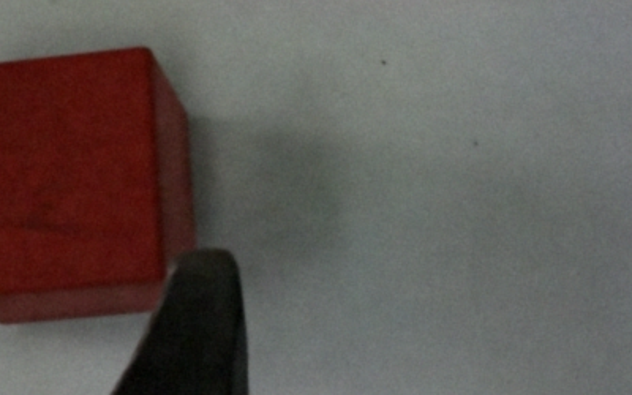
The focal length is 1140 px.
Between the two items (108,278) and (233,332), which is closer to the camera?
(233,332)

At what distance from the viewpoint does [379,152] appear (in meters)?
0.277

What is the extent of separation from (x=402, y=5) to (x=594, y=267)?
0.259 ft

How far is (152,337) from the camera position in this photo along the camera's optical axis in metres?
0.099

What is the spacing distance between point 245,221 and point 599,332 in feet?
0.282

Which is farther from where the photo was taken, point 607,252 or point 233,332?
point 607,252

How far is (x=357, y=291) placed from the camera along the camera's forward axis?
270 mm

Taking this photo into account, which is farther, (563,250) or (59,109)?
(563,250)

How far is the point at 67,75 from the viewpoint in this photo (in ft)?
0.767

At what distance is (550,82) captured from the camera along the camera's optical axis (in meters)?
0.279

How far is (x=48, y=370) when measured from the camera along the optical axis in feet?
0.888

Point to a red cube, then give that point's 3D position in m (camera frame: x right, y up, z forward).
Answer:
(60, 207), at (-0.051, -0.002, 0.228)

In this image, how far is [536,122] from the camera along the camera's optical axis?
10.89 inches

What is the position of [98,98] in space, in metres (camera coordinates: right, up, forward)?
(-0.045, 0.020, 0.232)

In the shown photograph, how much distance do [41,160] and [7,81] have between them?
0.019 metres

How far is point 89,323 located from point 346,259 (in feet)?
0.209

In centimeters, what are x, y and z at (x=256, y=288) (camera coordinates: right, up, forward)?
(-1.4, -2.2, 27.2)

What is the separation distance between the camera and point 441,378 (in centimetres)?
26.5
